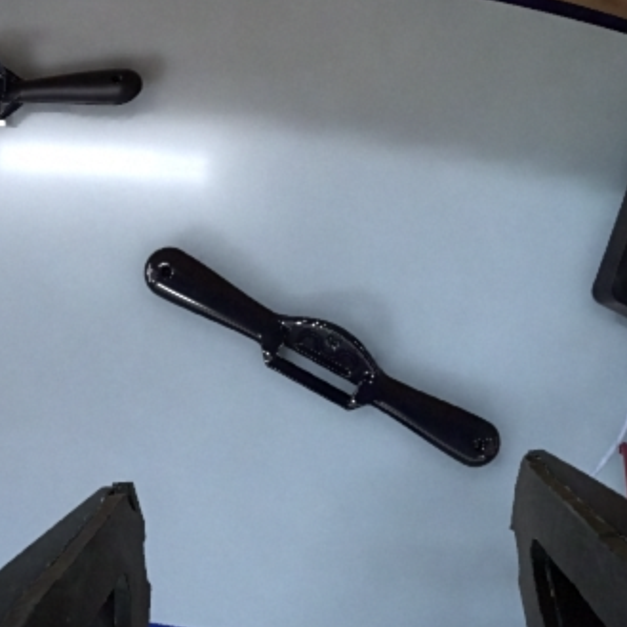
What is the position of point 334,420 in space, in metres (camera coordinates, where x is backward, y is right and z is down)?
(-0.354, 0.011, 0.056)

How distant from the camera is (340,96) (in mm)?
359

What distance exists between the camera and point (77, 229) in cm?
35.7

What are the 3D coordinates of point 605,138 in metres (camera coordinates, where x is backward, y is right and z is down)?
(-0.359, 0.166, -0.104)

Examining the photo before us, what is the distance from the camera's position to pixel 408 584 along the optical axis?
35.2 cm

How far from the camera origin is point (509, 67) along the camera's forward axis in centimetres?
36.0

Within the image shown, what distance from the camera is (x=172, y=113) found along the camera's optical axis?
0.359 meters

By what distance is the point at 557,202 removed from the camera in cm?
35.8

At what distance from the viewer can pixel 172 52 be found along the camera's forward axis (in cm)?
36.0

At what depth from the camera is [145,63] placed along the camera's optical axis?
359mm

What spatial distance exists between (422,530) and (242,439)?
109 mm

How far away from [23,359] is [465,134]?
0.894 ft

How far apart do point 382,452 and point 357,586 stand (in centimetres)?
7.7

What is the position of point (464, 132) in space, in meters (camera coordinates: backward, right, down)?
(-0.359, 0.081, -0.100)

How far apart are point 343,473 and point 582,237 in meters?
0.185

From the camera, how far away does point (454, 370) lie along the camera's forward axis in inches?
13.98
